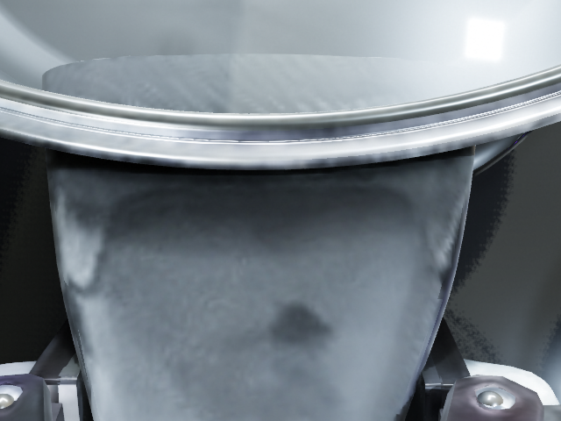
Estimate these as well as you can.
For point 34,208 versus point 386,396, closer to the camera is point 386,396.
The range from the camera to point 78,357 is 10.3 centimeters.
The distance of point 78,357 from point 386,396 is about 4.3 centimeters.
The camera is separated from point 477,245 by 25.0 centimeters.
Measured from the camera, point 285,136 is 10.3 centimeters away.
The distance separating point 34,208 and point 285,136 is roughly 17.6 centimeters.
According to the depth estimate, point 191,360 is 9.7 centimeters from the camera.
